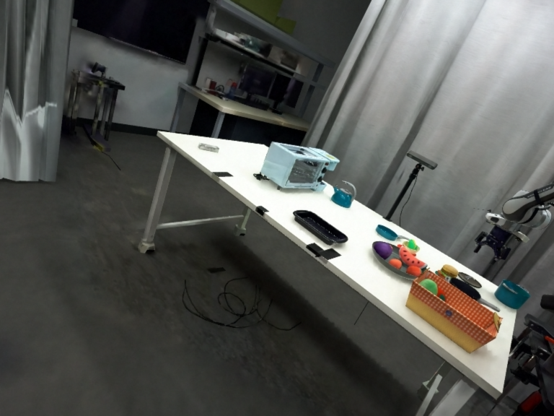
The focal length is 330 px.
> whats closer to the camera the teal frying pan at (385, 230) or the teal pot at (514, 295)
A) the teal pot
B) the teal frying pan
A)
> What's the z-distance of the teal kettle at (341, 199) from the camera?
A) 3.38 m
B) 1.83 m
B)
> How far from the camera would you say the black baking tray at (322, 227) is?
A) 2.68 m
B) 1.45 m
B)
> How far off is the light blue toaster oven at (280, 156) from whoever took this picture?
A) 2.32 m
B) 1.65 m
B)
